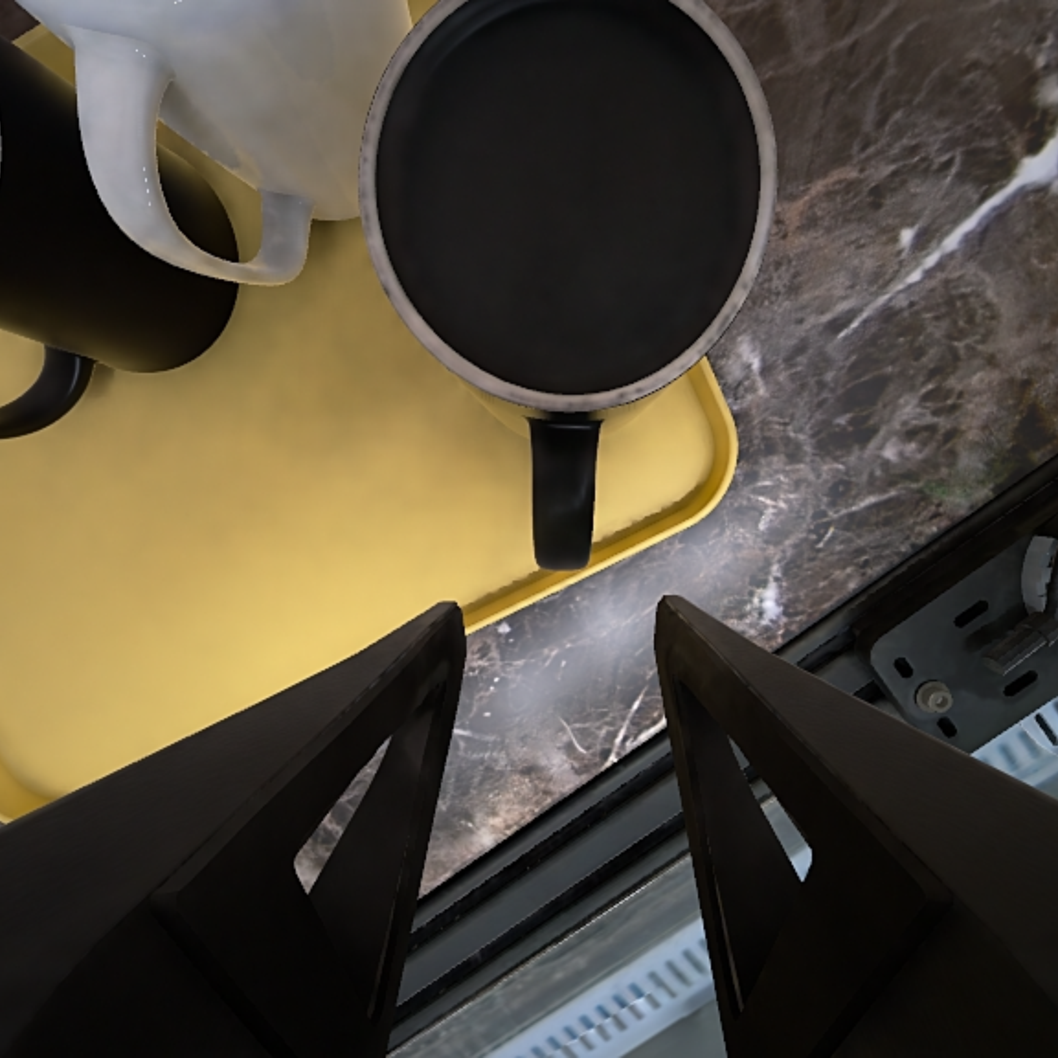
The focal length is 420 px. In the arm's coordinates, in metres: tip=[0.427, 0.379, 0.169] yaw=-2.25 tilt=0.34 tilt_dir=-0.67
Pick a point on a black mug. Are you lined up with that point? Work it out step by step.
Black mug: at (612, 199)
Where the gripper would land: (560, 548)
Error right in the picture ≈ 0.011 m
Error up in the picture ≈ 0.088 m
Picture right, in the arm's axes = (cos(yaw), sin(yaw)) = (cos(-2.25), sin(-2.25)) = (-0.628, -0.778)
Picture up, in the arm's axes = (-sin(yaw), cos(yaw)) = (0.778, -0.628)
Move = error right × picture right + error up × picture up = 0.011 × (-0.628, -0.778) + 0.088 × (0.778, -0.628) = (0.062, -0.064) m
Target = tip + move = (0.427, 0.379) + (0.062, -0.064) = (0.489, 0.315) m
Distance to move = √(0.062² + (-0.064)²) = 0.089 m
Lined up (within 0.02 m)? 0.089 ≥ 0.02, so no
